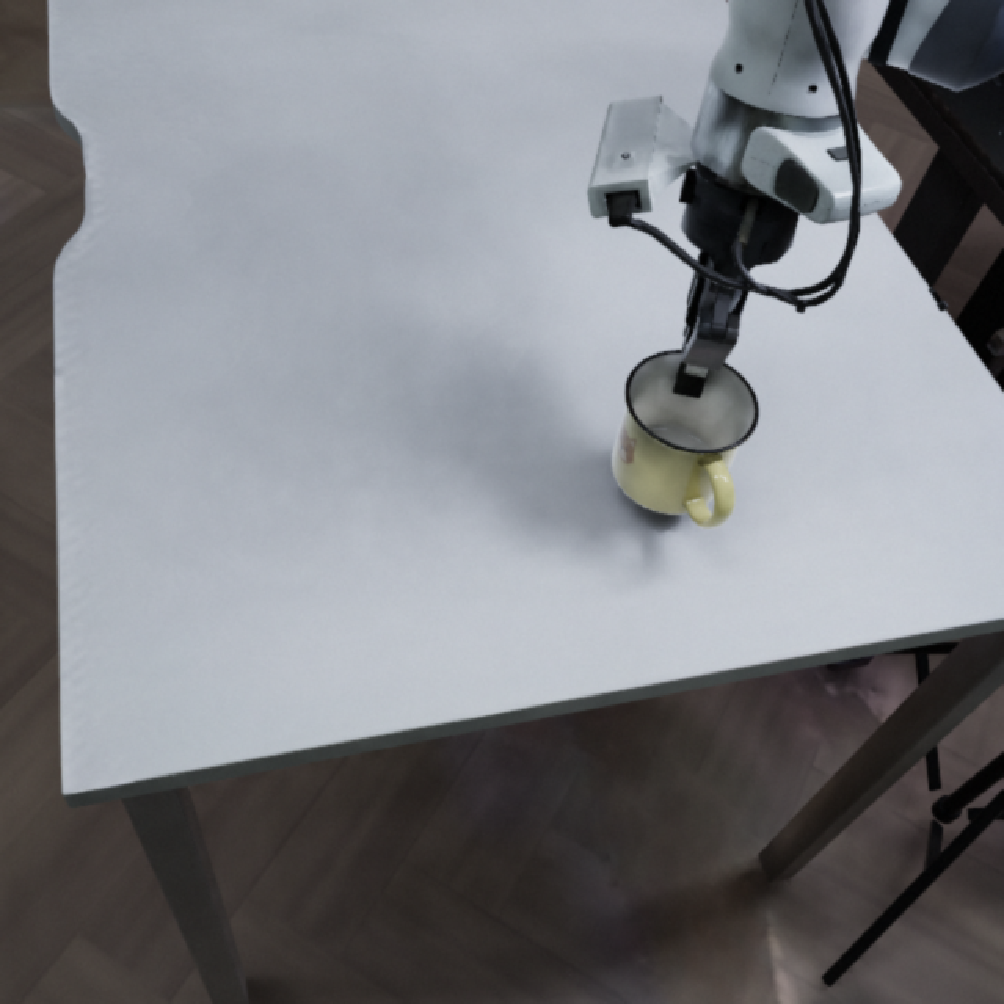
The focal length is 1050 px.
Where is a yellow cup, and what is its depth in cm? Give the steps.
Location: (686, 469)
Endpoints: (621, 420), (736, 451)
Apparent size = sqrt((736 - 621)^2 + (451 - 420)^2) = 119 px
Actual size ≈ 8.5 cm
Distance from the camera = focal length * actual size / apparent size = 1050 * 8.5 / 119 = 75.0 cm
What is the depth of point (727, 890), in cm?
138.5
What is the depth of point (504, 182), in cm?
103.8
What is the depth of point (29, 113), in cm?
215.5
